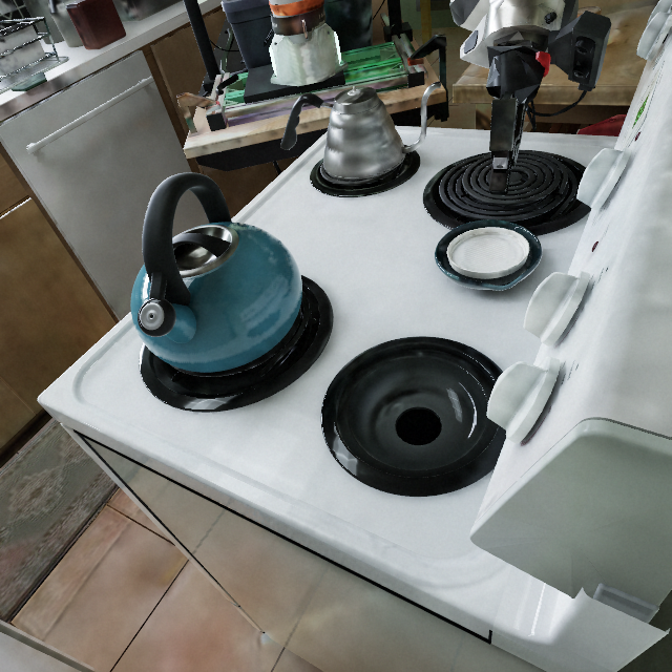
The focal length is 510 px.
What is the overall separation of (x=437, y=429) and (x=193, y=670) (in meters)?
1.025

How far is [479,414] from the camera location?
0.513 meters

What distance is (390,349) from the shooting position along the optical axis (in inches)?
22.24

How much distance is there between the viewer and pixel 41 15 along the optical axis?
6.060 feet

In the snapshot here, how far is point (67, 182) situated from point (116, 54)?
463 mm

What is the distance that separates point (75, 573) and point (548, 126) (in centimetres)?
203.2

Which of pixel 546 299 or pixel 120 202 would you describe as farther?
pixel 120 202

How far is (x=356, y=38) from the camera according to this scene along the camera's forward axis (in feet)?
4.306

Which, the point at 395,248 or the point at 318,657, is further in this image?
the point at 318,657

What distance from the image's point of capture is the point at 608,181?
384 mm

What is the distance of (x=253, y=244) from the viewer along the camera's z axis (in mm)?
557

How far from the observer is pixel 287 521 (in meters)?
0.444

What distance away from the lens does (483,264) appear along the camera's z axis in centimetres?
61.8

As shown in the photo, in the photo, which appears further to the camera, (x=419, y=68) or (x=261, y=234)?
(x=419, y=68)

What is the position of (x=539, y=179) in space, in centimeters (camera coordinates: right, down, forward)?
(28.8, -22.2, 72.5)

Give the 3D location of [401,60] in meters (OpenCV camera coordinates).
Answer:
(0.163, -0.686, 1.274)

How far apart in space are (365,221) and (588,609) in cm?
59.6

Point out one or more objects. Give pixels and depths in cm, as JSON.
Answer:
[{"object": "silver gooseneck kettle", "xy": [373, 149], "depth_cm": 81.0}, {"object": "small white dish", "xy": [465, 251], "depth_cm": 64.4}, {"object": "blue kettle", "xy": [259, 298], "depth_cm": 53.0}]
